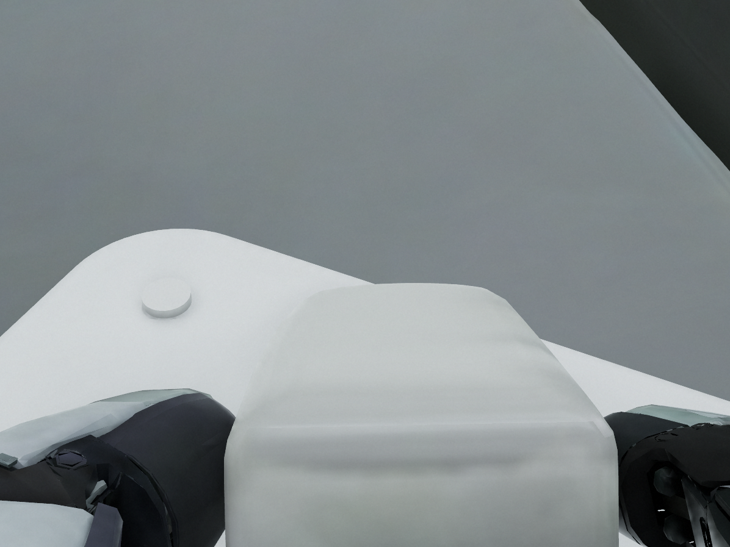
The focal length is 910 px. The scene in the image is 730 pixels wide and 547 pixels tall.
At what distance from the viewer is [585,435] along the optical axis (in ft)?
0.380

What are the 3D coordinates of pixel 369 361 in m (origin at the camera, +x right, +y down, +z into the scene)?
(0.001, 0.014, 0.140)

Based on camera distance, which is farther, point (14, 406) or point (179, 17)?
point (179, 17)

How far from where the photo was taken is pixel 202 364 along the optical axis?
0.246m

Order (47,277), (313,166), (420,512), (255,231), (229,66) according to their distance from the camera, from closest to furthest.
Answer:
(420,512), (47,277), (255,231), (313,166), (229,66)

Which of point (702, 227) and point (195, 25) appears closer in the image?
point (702, 227)

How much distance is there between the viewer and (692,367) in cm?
37.3

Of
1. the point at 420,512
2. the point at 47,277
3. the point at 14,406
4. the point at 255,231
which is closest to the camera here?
the point at 420,512

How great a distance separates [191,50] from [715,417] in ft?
1.604

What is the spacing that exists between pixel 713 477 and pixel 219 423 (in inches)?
2.82

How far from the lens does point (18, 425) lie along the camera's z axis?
0.120m

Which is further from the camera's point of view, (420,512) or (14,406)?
(14,406)

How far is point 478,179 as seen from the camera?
47.0 cm

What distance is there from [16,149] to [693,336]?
0.351 m

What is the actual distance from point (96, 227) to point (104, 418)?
1.068 ft

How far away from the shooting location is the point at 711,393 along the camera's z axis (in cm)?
36.3

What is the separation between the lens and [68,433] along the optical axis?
118mm

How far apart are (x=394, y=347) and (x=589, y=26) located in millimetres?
506

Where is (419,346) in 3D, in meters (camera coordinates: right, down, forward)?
(0.009, 0.012, 0.150)

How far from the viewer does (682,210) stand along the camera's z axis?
45.3 cm

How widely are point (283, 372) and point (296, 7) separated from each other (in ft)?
1.697

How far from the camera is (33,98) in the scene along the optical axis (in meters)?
0.522

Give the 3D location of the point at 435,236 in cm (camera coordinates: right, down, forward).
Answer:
(3.4, -1.8, 43.4)
